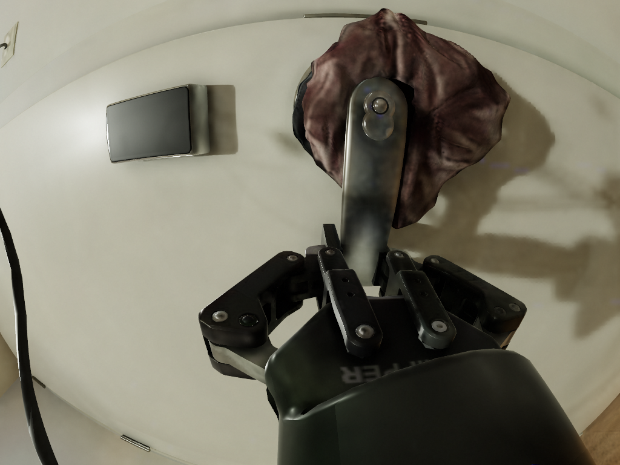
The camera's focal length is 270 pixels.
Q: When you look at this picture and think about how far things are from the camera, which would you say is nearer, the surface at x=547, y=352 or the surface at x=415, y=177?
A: the surface at x=415, y=177
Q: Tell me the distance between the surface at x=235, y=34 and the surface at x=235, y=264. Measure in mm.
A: roughly 183 mm
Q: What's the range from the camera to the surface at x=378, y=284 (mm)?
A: roughly 144 mm
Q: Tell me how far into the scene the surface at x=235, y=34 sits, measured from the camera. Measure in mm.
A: roughly 150 mm
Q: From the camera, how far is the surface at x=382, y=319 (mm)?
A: roughly 88 mm
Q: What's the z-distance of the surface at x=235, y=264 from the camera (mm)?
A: roughly 222 mm
